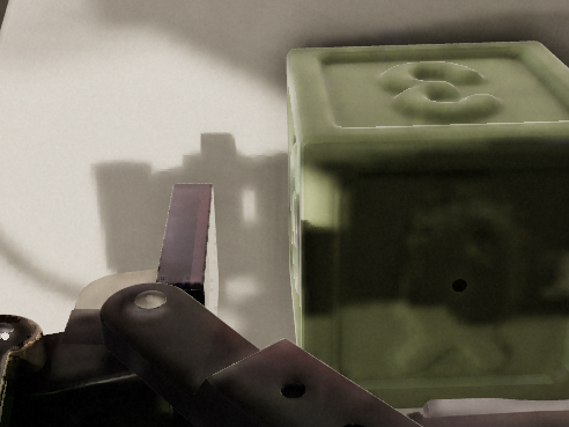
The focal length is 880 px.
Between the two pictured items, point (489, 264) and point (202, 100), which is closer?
point (489, 264)

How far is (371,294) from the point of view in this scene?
153 mm

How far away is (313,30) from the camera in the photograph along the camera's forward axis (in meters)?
0.185

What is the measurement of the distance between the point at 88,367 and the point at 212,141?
9.1cm

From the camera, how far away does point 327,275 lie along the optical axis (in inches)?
5.85

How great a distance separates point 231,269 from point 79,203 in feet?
0.127

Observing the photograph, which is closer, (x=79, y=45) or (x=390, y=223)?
(x=390, y=223)

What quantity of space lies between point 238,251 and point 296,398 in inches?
4.64

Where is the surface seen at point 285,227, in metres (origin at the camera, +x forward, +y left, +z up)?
(0.205, 0.000, -0.003)

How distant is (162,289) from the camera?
117mm

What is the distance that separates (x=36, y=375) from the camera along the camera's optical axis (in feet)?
0.361

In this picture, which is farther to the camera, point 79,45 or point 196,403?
point 79,45

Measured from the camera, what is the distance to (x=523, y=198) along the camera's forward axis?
146mm

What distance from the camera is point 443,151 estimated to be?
0.140m

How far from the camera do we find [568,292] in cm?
15.4

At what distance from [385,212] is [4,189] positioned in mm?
96

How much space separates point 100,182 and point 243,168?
0.032 meters

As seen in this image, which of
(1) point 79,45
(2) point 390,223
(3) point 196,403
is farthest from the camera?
(1) point 79,45

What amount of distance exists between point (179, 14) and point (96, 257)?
0.200 ft

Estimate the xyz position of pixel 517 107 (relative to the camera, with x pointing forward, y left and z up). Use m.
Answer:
(0.155, -0.040, 0.018)

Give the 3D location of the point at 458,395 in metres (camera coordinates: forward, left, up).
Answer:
(0.161, -0.032, -0.033)

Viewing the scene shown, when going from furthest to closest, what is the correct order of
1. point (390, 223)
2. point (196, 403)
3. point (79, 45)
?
point (79, 45) → point (390, 223) → point (196, 403)

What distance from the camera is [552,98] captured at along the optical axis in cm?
15.9
